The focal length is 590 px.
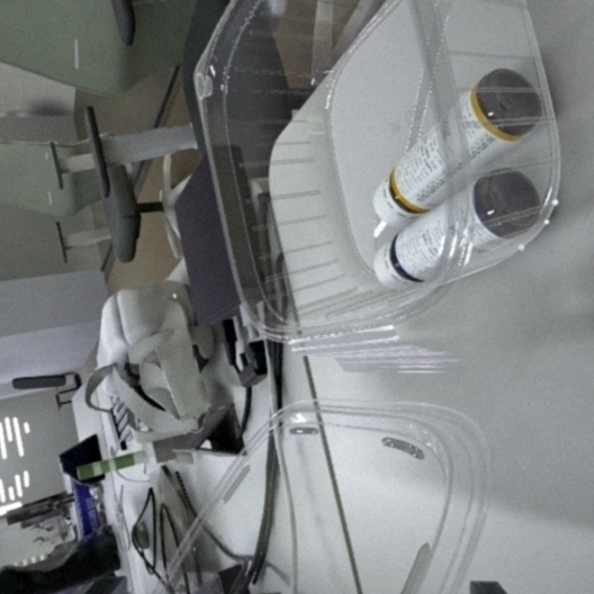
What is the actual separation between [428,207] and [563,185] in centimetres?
5.4

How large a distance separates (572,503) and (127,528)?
1651mm

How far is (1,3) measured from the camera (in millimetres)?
1285

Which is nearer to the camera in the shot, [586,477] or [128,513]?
[586,477]

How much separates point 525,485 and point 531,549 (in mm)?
27

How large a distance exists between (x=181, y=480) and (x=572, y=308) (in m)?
0.729

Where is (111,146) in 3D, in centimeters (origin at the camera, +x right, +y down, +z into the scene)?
(-45.8, -37.2, 147.7)

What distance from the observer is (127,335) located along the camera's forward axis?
1.809 ft

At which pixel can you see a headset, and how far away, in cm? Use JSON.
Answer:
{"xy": [169, 347], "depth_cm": 54.4}

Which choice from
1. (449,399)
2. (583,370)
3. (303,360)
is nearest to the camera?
(583,370)

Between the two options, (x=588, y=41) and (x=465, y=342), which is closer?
(x=588, y=41)

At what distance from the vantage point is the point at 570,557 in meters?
0.217

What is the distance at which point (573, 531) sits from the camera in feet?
0.702

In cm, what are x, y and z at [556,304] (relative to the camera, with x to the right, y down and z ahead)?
(9.0, 0.3, 20.5)

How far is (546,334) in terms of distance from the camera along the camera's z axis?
0.211 meters

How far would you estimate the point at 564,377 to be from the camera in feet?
0.679

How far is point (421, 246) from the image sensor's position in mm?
226

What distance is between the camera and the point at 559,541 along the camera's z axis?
221 mm
